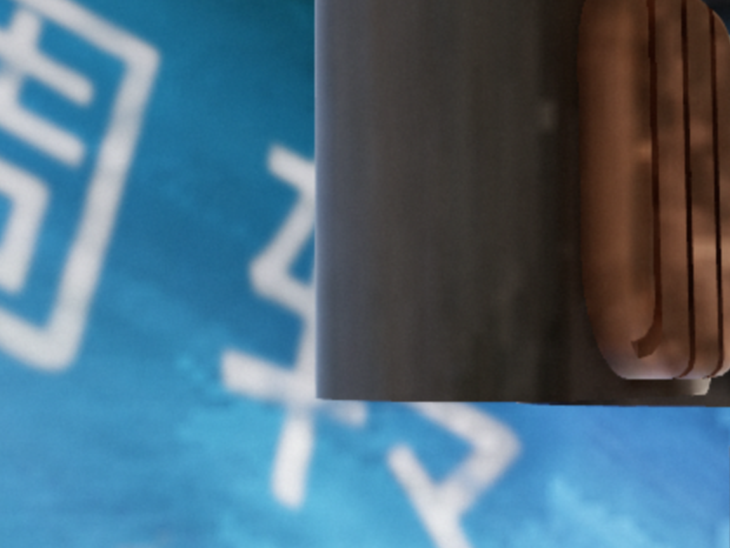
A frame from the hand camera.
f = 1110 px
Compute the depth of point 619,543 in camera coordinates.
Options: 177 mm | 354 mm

177 mm

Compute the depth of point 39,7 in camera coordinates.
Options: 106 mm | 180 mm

180 mm

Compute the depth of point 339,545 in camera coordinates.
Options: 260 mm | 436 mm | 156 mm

156 mm

